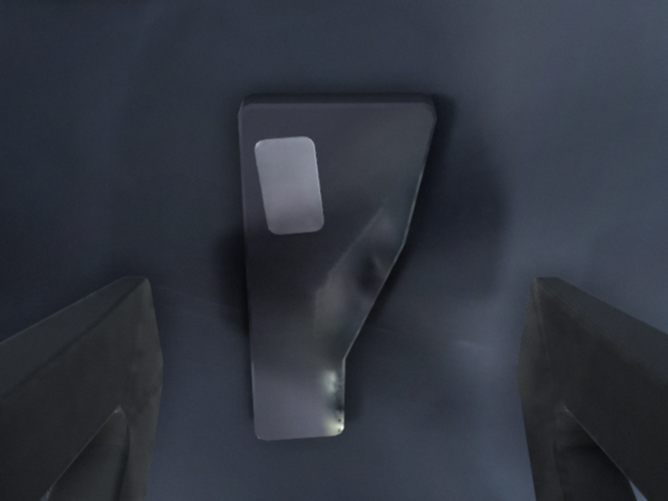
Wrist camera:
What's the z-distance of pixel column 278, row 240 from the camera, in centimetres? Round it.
9 cm, roughly.
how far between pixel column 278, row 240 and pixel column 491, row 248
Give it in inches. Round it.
I'd say 1 in.
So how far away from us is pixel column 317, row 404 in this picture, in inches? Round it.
About 4 in.
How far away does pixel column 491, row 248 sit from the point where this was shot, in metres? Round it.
Its depth is about 0.09 m.
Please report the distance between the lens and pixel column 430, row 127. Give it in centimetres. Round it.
Approximately 8 cm.
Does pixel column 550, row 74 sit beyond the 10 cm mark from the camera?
No
